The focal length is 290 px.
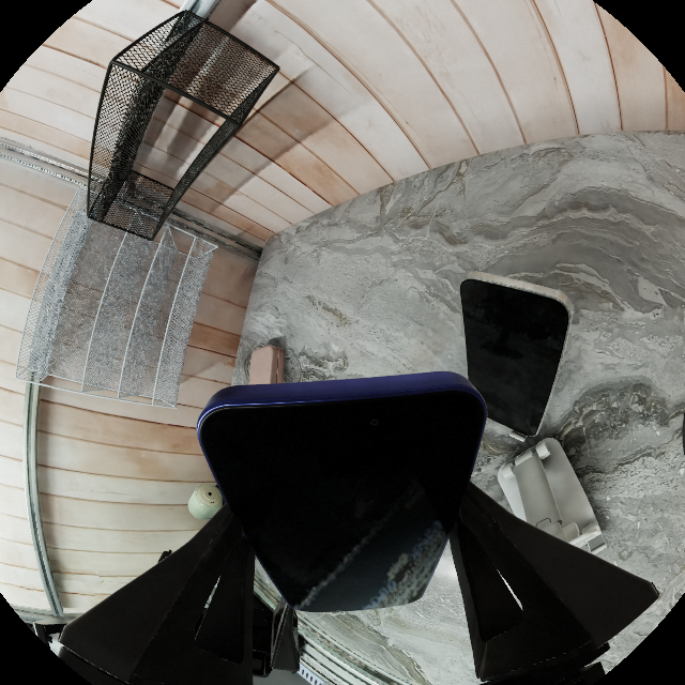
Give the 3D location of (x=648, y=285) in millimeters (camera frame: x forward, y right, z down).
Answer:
(157, 278, -52)

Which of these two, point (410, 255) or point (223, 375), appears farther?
point (223, 375)

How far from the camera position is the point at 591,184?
0.665 ft

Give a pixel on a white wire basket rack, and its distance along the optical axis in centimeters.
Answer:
(151, 270), 41.6 centimeters

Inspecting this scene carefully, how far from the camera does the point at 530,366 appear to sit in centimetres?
16.1

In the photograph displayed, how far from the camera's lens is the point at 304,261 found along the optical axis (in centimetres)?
51.4

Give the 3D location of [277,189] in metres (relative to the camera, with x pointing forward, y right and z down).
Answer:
(0.473, -0.118, -0.277)

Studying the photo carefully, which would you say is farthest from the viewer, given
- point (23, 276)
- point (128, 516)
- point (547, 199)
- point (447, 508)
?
point (128, 516)

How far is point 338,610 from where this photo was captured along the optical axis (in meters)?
0.111

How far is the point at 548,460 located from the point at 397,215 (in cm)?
35.6

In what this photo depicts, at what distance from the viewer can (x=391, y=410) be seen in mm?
61

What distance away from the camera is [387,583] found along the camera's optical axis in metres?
0.097

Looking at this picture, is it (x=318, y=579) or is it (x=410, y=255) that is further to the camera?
(x=410, y=255)

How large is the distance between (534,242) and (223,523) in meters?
0.334

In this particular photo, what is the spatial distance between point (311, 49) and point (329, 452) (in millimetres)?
377

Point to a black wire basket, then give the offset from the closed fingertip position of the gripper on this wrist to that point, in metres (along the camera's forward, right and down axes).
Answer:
(156,80), offset (0.028, -0.138, -0.247)

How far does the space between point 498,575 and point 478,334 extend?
14.7 cm

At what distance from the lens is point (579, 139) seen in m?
0.210

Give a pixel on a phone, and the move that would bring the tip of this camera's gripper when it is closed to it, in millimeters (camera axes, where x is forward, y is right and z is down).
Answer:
(282, 460), offset (-27, -17, -27)

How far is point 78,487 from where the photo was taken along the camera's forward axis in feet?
1.257
